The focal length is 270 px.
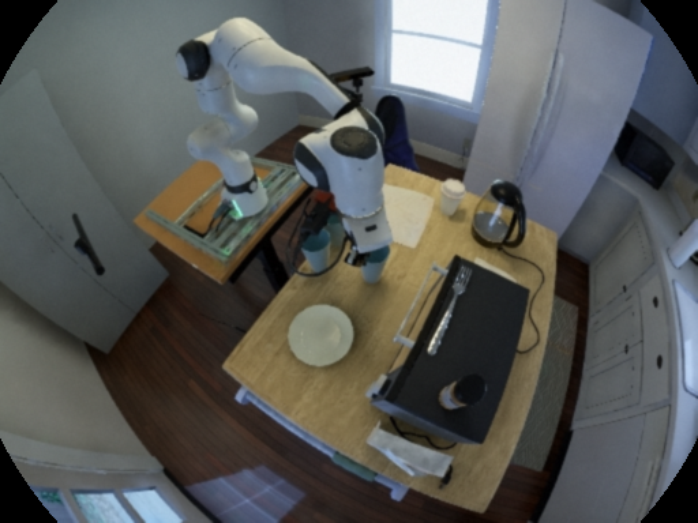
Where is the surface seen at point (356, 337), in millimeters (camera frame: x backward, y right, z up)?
(-692, 20, -199)

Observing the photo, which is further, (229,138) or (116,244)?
(116,244)

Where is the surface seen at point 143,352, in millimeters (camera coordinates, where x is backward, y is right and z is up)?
(-1537, -1543, -682)

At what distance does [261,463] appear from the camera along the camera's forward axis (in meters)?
1.16

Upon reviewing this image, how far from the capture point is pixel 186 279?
1.90m

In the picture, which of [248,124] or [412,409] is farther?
[248,124]

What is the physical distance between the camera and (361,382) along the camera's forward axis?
0.62 metres

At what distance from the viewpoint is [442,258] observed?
82.7 centimetres

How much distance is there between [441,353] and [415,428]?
0.25 metres

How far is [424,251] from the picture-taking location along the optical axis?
33.28 inches

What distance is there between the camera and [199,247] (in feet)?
3.00

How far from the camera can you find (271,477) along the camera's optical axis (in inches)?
43.97

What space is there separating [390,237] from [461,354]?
0.26m

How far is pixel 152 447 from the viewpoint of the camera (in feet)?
3.73

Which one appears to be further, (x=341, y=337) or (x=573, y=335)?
(x=573, y=335)

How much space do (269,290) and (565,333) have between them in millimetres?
2197

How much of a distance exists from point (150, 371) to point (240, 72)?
6.521 feet
